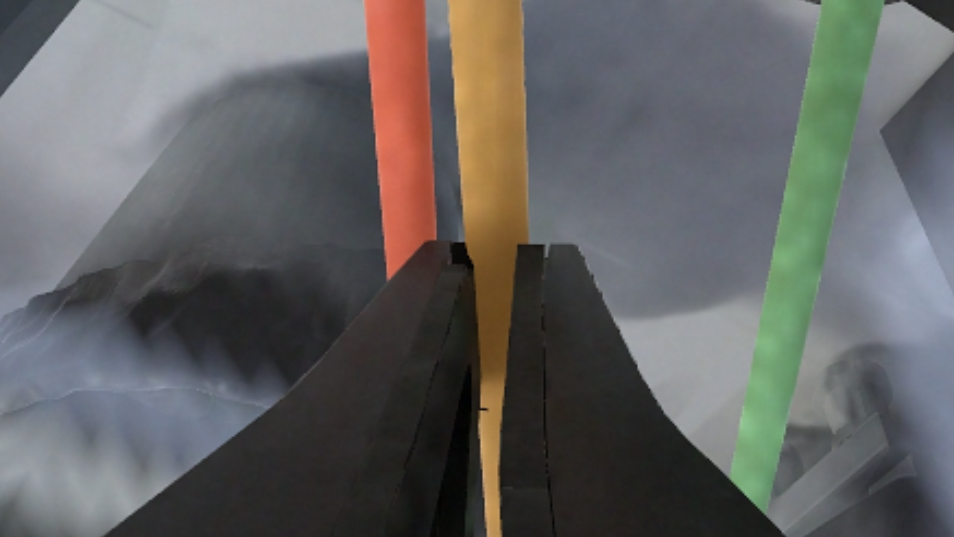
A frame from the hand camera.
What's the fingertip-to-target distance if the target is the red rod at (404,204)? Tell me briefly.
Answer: Measured at the fingertips, my distance to the red rod at (404,204) is 17 millimeters.
